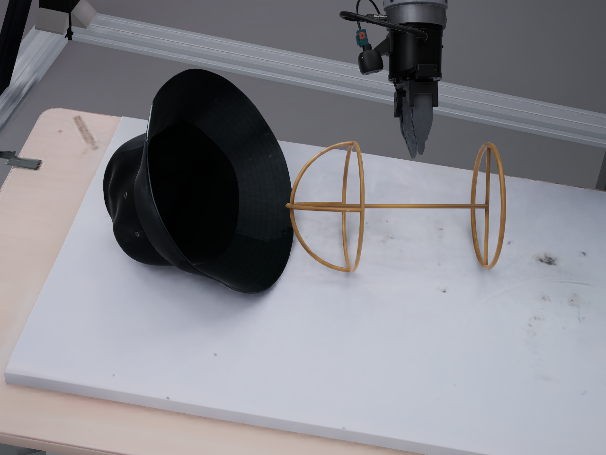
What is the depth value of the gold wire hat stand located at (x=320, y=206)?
approximately 1.61 meters

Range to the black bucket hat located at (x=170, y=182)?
approximately 1.69 meters

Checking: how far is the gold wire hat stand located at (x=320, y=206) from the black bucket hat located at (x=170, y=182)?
approximately 0.21 meters

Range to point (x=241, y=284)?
approximately 1.58 meters

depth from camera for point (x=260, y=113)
approximately 1.68 meters

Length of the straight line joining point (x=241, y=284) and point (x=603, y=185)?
approximately 0.72 meters

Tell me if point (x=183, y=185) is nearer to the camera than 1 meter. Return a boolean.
false

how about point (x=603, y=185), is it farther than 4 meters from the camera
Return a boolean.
false

